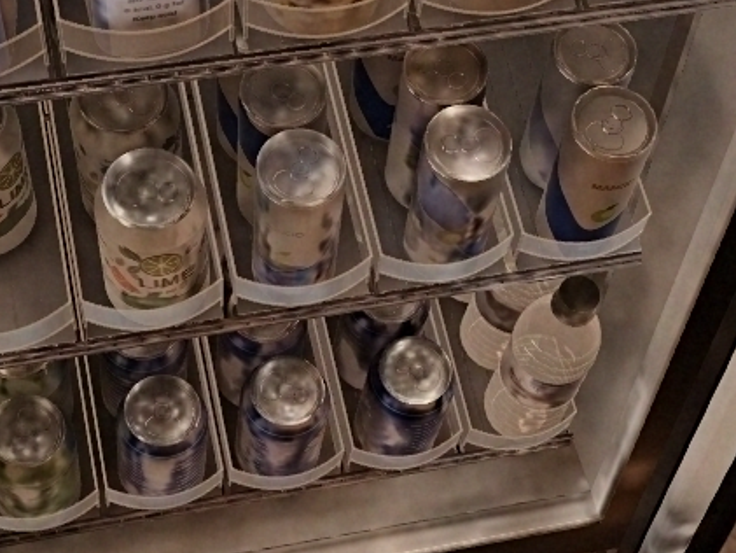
Nearer to camera: the clear bottle seen at x=534, y=391, or the slim can seen at x=467, y=163? Closer: the slim can
Of the two, the white soda can seen at x=142, y=244 and pixel x=635, y=326, which one is farther back? Pixel x=635, y=326, I'd say.
From the camera, how far is pixel x=369, y=483? Approximately 133.0 cm.
Find the depth of pixel x=7, y=469. Around 111.5 cm.
Give the 3D distance separating the clear bottle seen at x=534, y=391 and the white soda can seen at x=142, y=244. ~38.7 cm
what is distance of the dark blue can seen at x=401, y=391 to the camera Roughly 117.2 cm.
How far away from the viewer does pixel x=437, y=151 sit? Depth: 94.9 cm.
